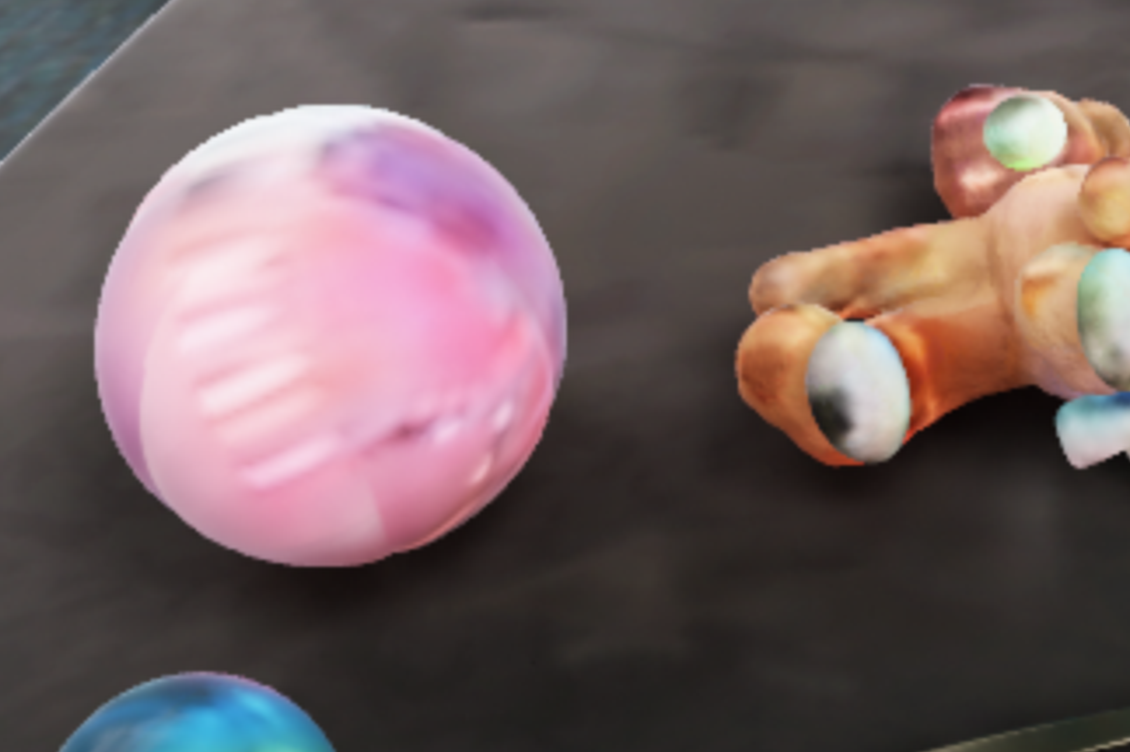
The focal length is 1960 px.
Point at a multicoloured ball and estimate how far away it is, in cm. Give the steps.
Location: (341, 288)
Endpoints: (162, 503), (494, 171)
Apparent size = sqrt((494 - 162)^2 + (503 - 171)^2) = 470 px
Real size ≈ 10.5 cm
Depth = focal length * real size / apparent size = 1960 * 10.5 / 470 = 43.8 cm
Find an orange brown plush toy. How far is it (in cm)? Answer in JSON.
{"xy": [1096, 316], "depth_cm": 43.4}
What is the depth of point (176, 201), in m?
0.442
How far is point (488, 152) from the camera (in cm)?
59.9
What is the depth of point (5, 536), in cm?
51.0
